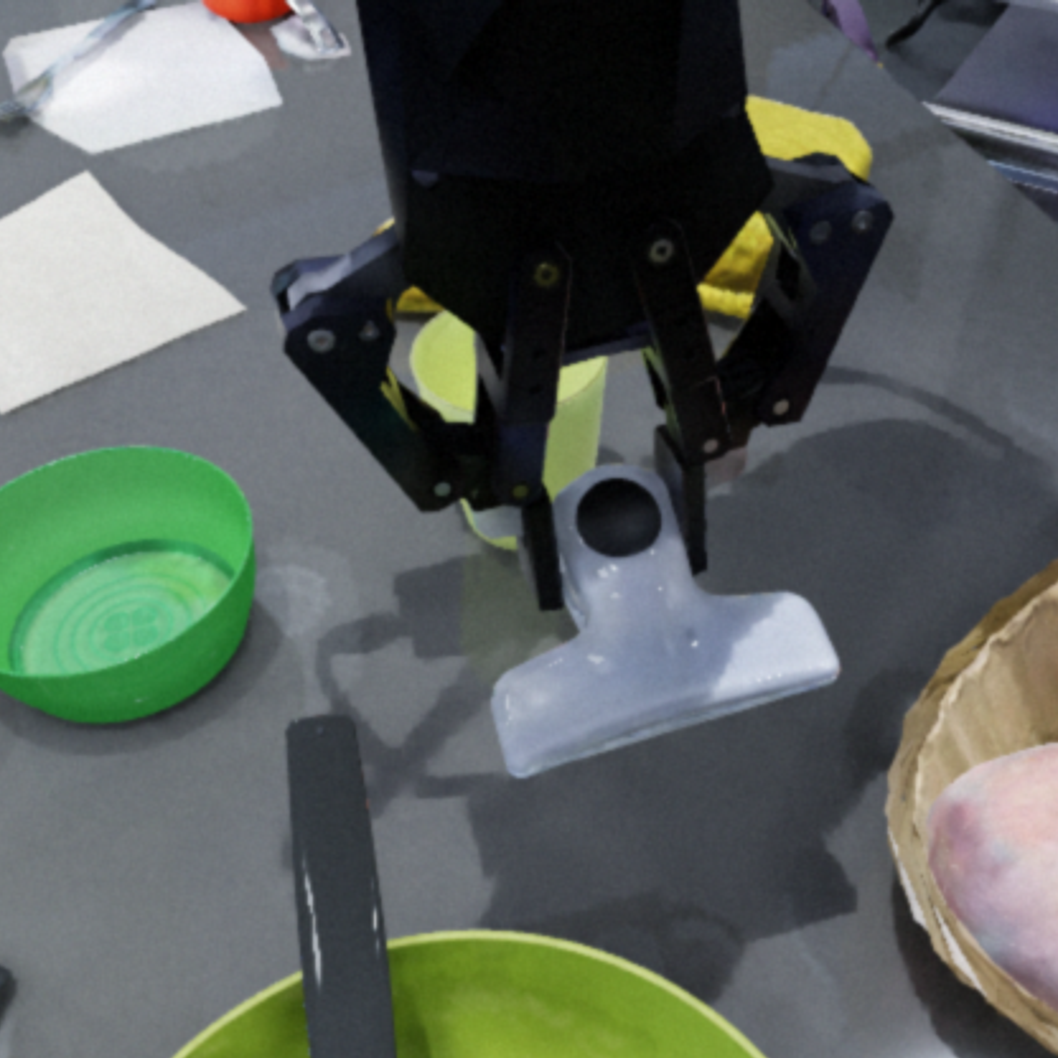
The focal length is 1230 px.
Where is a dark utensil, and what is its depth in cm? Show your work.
Location: (336, 812)
Edges: (303, 972), (388, 964)
Size in the image = √((388 − 303)² + (972 − 964)²) = 85 px
True size ≈ 2.1 cm
Depth = focal length × true size ÷ size in the image = 1230 × 2.1 ÷ 85 = 30.4 cm
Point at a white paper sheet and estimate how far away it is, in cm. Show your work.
Location: (161, 90)
Edges: (43, 102), (254, 48)
Size in the image = √((254 − 43)² + (102 − 48)²) = 218 px
True size ≈ 14.2 cm
Depth = focal length × true size ÷ size in the image = 1230 × 14.2 ÷ 218 = 80.1 cm
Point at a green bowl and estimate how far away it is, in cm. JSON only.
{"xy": [136, 545], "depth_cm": 52.7}
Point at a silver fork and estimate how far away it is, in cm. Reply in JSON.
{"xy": [39, 87], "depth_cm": 80.2}
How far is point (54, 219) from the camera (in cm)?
69.8
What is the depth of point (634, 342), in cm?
28.0
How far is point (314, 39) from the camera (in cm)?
83.0
